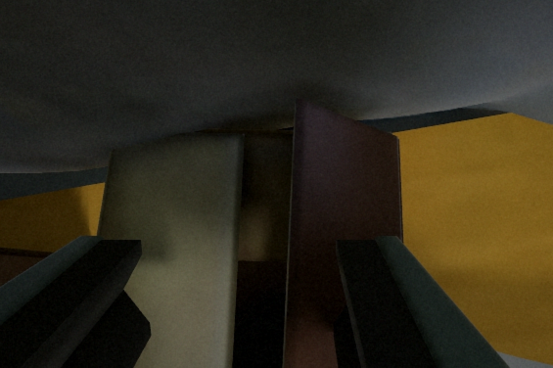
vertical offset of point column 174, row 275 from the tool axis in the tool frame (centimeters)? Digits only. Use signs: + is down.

1.0

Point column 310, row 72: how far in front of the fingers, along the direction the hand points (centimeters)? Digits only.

2.2

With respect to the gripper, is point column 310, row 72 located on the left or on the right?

right

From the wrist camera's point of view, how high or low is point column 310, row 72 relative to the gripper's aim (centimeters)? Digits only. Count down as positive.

-4.2

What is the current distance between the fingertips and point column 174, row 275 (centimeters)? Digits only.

3.3

